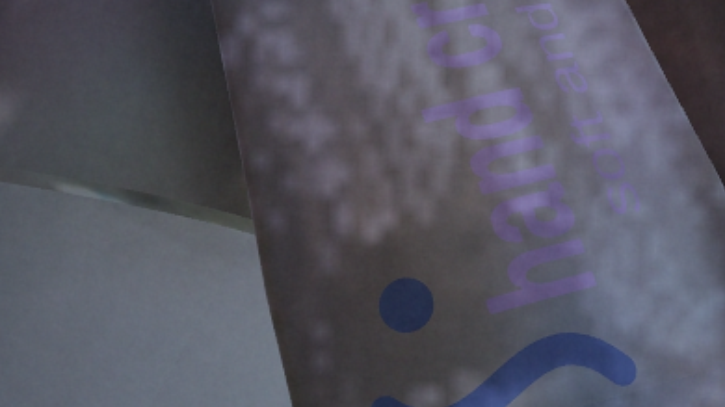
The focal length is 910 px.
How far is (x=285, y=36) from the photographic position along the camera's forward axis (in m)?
0.130

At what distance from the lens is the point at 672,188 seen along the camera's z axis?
0.121m

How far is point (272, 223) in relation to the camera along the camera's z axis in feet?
0.404

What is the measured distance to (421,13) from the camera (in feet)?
0.419

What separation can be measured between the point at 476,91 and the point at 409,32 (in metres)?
0.013

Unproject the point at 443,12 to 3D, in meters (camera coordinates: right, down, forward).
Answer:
(0.011, -0.027, 0.128)

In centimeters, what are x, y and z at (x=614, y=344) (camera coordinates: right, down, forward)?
(3.1, 1.7, 11.2)

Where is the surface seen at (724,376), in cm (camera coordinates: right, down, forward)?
(4.6, 2.2, 11.4)

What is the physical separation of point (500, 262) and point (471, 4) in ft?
0.127

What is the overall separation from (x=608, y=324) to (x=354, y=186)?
0.037 meters

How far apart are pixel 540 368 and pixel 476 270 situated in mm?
14

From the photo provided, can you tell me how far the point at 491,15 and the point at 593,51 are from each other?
1.5 centimetres

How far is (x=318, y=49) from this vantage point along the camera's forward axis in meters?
0.128

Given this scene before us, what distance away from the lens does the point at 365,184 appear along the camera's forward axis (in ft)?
0.392

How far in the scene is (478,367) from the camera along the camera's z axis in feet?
0.364

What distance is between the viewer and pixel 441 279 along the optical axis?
11.4 cm

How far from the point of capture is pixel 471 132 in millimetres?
120

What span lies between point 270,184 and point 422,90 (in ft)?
0.080
